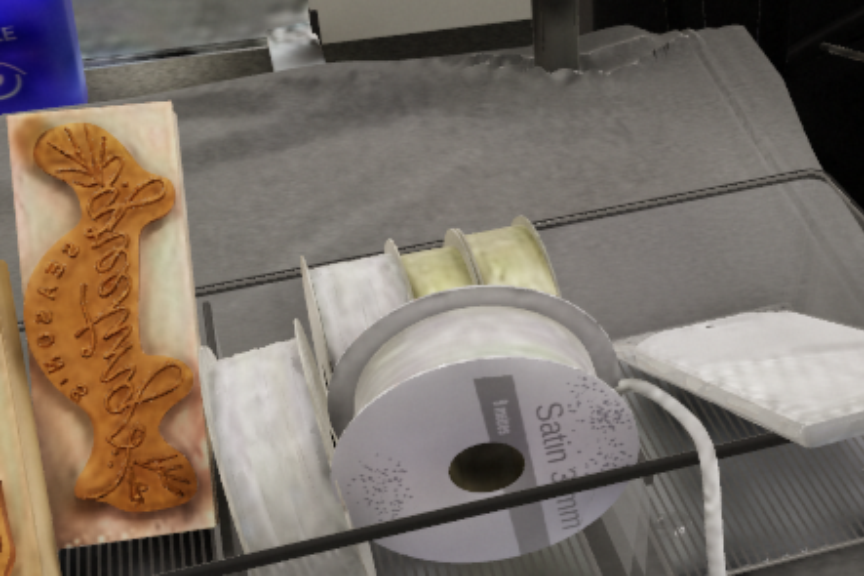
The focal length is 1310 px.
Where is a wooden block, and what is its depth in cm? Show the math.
Position in the image: (117, 174)
Edges: (88, 107), (133, 538)
Span in the image = sqrt((133 - 88)^2 + (538 - 107)^2) = 433 px
Physical span: about 13.4 cm
Distance from the camera = focal length * physical span / span in the image = 1310 * 13.4 / 433 = 40.5 cm
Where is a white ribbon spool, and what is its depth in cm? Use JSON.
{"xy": [517, 420], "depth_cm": 33.1}
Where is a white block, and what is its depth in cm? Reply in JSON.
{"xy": [749, 364], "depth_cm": 40.5}
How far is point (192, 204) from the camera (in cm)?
57.9
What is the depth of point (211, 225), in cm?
56.3
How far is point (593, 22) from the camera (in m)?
1.465
